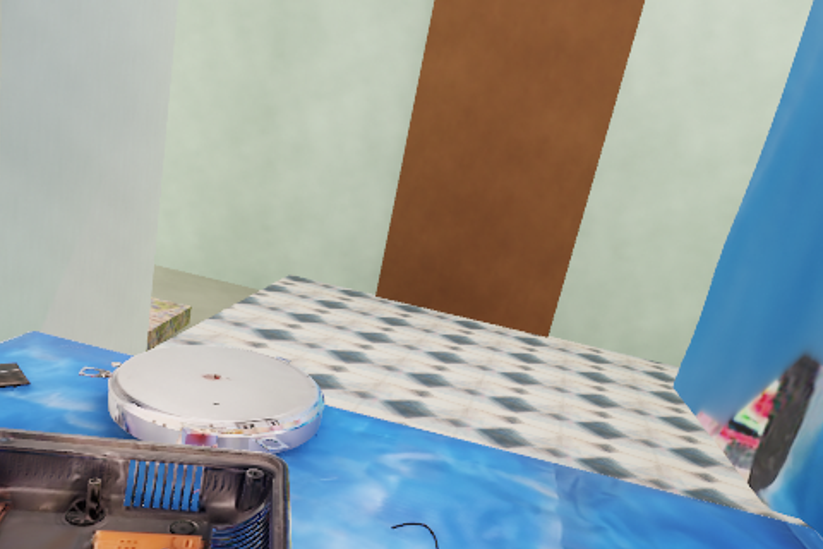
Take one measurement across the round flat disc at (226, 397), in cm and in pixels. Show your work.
True span ≈ 18.6 cm
Edges: (108, 385), (323, 408)
Span in the image = sqrt((323 - 108)^2 + (408 - 385)^2) = 216 px
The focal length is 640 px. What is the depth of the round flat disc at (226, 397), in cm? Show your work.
Depth = focal length * true span / span in the image = 640 * 18.6 / 216 = 55.1 cm
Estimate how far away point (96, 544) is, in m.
0.382
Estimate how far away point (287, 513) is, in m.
0.392
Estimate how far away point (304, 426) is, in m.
0.562
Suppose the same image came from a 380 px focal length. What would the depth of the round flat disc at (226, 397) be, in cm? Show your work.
Depth = focal length * true span / span in the image = 380 * 18.6 / 216 = 32.7 cm
